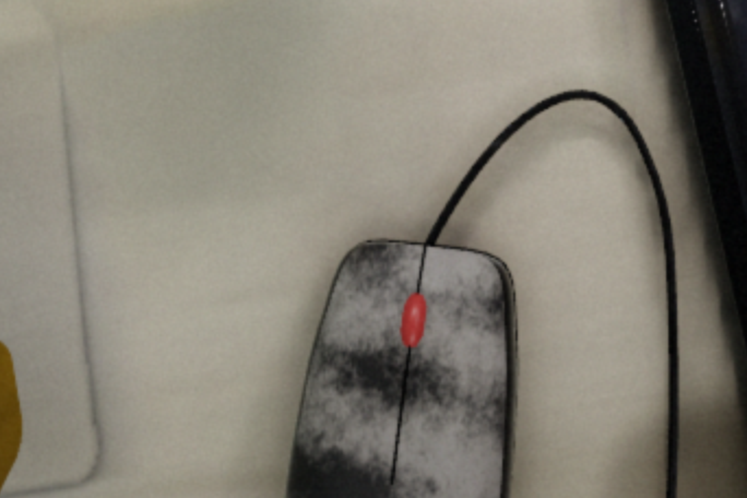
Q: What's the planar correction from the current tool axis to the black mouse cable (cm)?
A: right 4.2, up 1.1
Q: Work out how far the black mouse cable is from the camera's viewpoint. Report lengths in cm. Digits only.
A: 20.3
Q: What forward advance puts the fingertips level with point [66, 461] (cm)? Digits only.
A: 10.7
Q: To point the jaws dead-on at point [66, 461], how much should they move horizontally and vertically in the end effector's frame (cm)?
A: left 11.0, down 9.9
